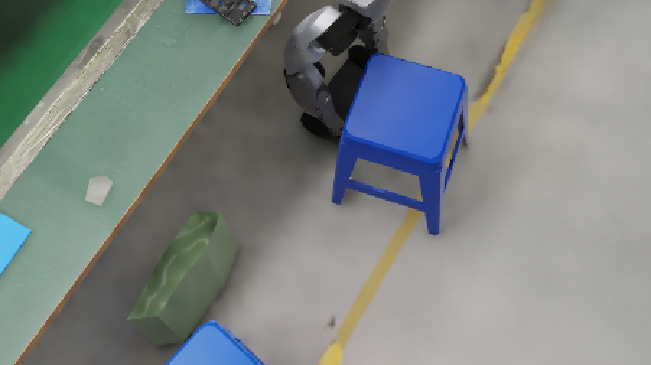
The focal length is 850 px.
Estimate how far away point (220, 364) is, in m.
1.965
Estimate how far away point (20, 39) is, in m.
2.056
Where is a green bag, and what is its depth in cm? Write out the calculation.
Pixel: (204, 261)
Edges: (146, 336), (226, 223)
Apparent size = √((226 − 146)² + (336 − 223)²) = 138 px
Physical size ≈ 36.7 cm
Depth = focal length × physical size / apparent size = 850 × 36.7 / 138 = 226.1 cm
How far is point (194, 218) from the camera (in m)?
2.262
